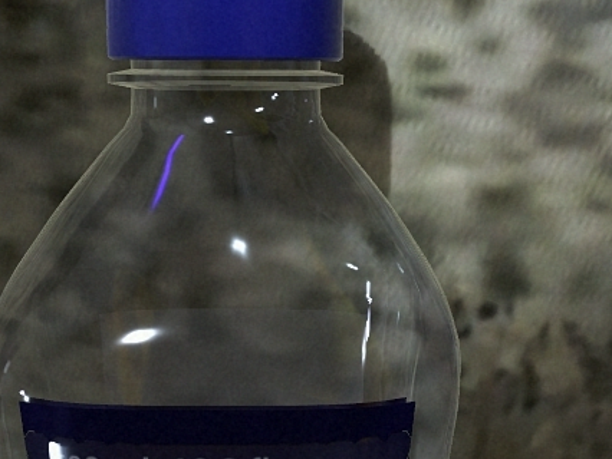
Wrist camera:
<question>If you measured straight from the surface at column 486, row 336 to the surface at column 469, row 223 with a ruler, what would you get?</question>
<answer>Straight line: 22 millimeters.</answer>
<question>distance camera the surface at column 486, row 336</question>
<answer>Approximately 156 millimeters.</answer>
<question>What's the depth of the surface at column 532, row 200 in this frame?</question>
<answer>Roughly 151 millimeters from the viewpoint.</answer>
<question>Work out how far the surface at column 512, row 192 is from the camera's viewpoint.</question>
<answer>Roughly 151 millimeters.</answer>
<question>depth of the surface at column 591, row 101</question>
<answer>148 millimeters.</answer>
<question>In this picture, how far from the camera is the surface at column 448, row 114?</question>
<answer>Looks like 148 millimeters.</answer>
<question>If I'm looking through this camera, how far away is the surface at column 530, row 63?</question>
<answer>Approximately 147 millimeters.</answer>
